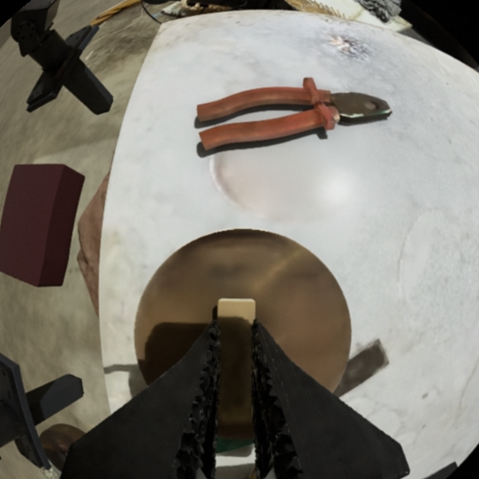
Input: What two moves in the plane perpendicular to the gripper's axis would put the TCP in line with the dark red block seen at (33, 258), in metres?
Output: The gripper should go 0.38 meters left and 0.06 meters down.
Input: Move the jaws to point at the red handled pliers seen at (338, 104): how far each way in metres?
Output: It needs 0.09 meters right and 0.12 meters up.
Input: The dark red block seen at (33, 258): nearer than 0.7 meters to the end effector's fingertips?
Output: yes
